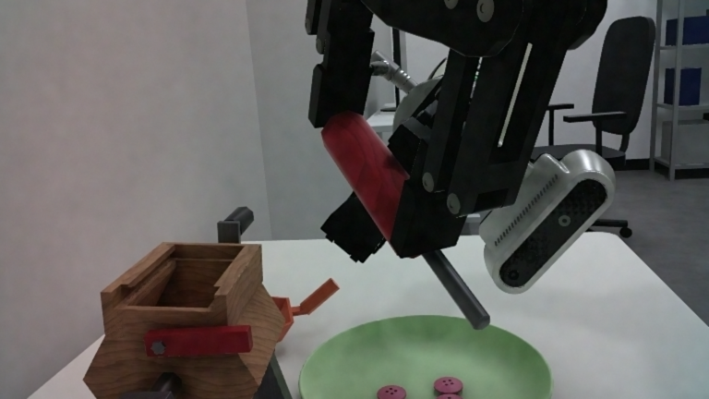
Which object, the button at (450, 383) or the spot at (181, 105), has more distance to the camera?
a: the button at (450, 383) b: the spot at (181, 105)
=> b
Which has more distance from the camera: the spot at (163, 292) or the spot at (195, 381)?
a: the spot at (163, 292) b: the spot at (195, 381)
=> a
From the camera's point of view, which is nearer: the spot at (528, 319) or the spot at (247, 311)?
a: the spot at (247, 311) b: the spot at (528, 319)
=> a
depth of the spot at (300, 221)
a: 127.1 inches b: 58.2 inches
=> b
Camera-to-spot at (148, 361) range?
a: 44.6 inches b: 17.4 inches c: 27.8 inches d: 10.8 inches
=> d
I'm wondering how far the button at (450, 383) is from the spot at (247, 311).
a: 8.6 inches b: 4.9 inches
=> a
